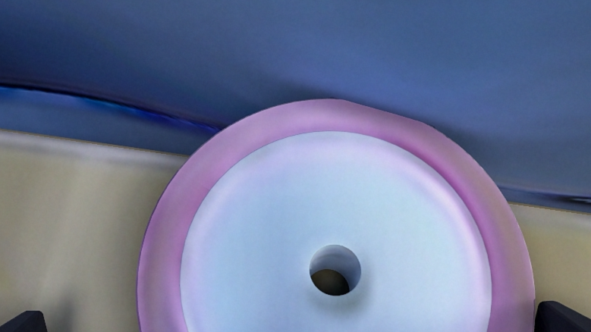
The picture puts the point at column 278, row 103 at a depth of 13.7 centimetres.
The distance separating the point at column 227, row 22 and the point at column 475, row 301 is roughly 7.1 centimetres.
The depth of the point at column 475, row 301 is 10.8 centimetres.
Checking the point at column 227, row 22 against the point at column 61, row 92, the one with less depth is the point at column 227, row 22.
